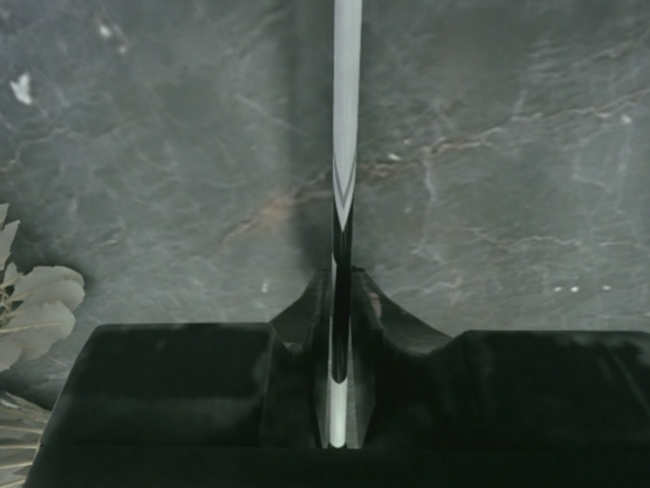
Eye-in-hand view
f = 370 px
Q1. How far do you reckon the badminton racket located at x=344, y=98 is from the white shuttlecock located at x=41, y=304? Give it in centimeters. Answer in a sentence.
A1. Measured in 3D, the distance from the badminton racket located at x=344, y=98 to the white shuttlecock located at x=41, y=304 is 16.0 cm.

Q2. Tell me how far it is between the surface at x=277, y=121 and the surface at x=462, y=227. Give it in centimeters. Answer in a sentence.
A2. A straight line from the surface at x=277, y=121 to the surface at x=462, y=227 would be 8.4 cm long.

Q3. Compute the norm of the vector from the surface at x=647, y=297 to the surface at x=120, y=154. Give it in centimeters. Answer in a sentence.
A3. The surface at x=120, y=154 lies at a distance from the surface at x=647, y=297 of about 23.0 cm.

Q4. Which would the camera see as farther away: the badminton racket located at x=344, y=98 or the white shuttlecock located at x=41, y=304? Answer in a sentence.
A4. Between the badminton racket located at x=344, y=98 and the white shuttlecock located at x=41, y=304, the object deeper in the scene is the white shuttlecock.

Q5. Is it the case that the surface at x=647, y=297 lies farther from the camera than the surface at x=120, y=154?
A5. Yep

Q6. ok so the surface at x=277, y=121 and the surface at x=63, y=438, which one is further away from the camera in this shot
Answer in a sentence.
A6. Of the pair the surface at x=277, y=121 and the surface at x=63, y=438, the one farther out is the surface at x=277, y=121.

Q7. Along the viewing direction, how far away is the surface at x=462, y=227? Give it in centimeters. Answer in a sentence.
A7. Relative to the camera, the surface at x=462, y=227 sits at a depth of 15.2 cm.

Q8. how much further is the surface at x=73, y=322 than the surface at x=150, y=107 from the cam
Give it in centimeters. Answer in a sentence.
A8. The surface at x=73, y=322 is farther from the camera than the surface at x=150, y=107 by 2.4 cm.

